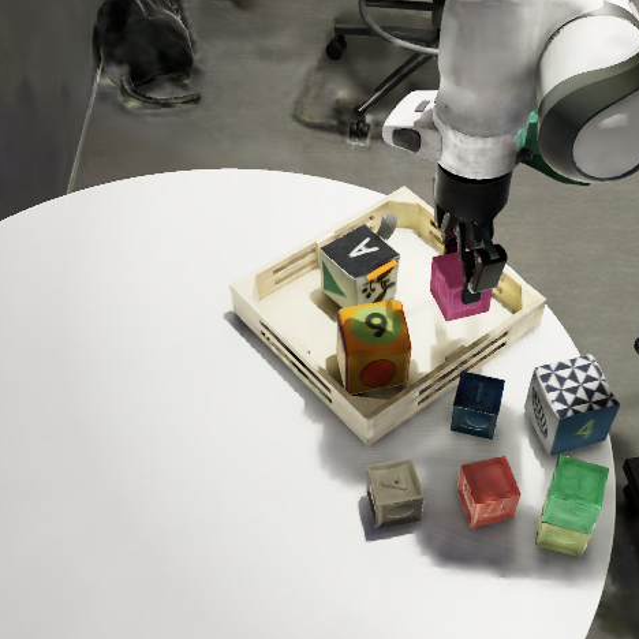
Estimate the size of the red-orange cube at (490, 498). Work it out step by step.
Real size ≈ 7.4 cm
Opposite edges: (481, 460), (496, 521)
Apparent size = √((496 - 481)² + (521 - 460)²) = 63 px
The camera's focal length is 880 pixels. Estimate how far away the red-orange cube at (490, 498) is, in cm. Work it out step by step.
Depth = focal length × real size / apparent size = 880 × 7.4 / 63 = 103.4 cm
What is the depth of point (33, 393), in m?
1.097
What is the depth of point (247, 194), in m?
1.312
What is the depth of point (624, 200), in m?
2.427
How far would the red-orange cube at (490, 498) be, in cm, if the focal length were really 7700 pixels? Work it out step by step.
Depth = focal length × real size / apparent size = 7700 × 7.4 / 63 = 904.4 cm
